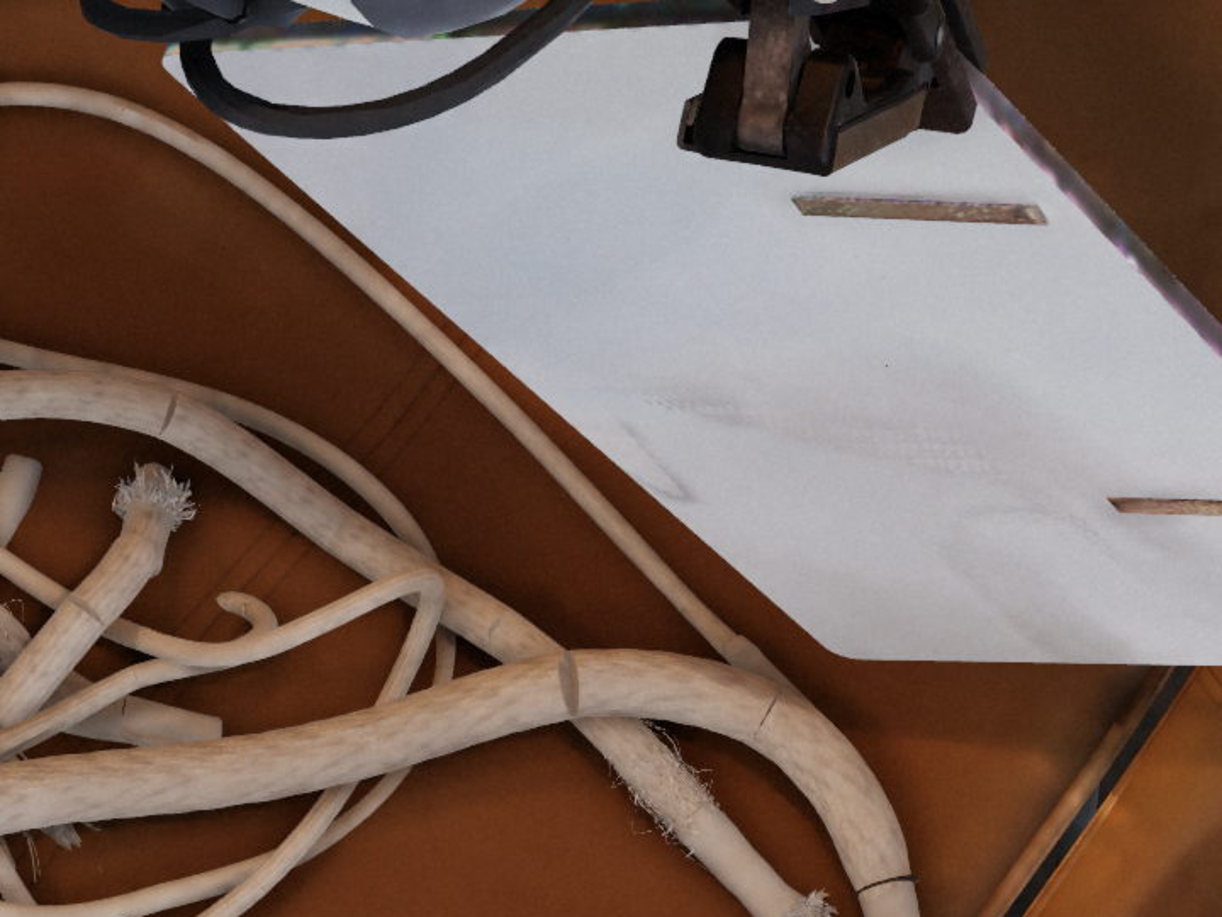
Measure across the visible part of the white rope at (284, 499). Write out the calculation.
Actual size ≈ 15.1 cm
Opposite edges: (18, 370), (519, 613)
Apparent size = √((519 - 18)² + (613 - 370)²) = 557 px
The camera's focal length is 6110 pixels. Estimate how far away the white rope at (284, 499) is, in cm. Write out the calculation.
Depth = focal length × actual size / apparent size = 6110 × 15.1 / 557 = 165.6 cm
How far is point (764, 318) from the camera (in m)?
1.383
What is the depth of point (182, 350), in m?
1.701
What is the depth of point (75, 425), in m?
1.687
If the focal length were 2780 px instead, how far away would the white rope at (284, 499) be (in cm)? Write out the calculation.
Depth = focal length × actual size / apparent size = 2780 × 15.1 / 557 = 75.4 cm
